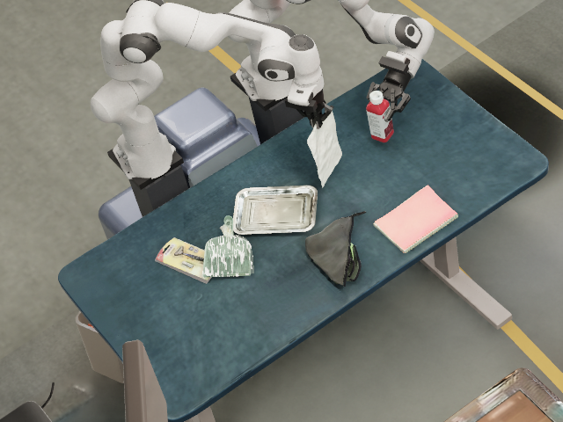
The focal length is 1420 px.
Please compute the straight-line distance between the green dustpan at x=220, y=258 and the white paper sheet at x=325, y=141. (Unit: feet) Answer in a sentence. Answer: The 3D distance between the green dustpan at x=220, y=258 and the white paper sheet at x=325, y=141 comes to 1.6 feet.
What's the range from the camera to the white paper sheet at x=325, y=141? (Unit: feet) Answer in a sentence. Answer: The white paper sheet at x=325, y=141 sits 14.4 feet from the camera.
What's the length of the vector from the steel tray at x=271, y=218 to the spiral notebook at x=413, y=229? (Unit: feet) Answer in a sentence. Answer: In the real scene, the steel tray at x=271, y=218 and the spiral notebook at x=413, y=229 are separated by 1.5 feet, point to point.
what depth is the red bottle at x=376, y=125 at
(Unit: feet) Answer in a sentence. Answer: The distance from the camera to the red bottle at x=376, y=125 is 14.6 feet.
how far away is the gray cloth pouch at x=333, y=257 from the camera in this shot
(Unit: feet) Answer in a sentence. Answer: From the lens, the gray cloth pouch at x=333, y=257 is about 13.9 feet away.
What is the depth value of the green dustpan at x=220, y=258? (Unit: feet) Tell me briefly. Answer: The green dustpan at x=220, y=258 sits 14.1 feet from the camera.
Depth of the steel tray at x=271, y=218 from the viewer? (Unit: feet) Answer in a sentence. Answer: Measured from the camera, the steel tray at x=271, y=218 is 14.5 feet away.
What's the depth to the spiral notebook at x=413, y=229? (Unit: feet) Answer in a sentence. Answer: The range from the camera to the spiral notebook at x=413, y=229 is 14.1 feet.
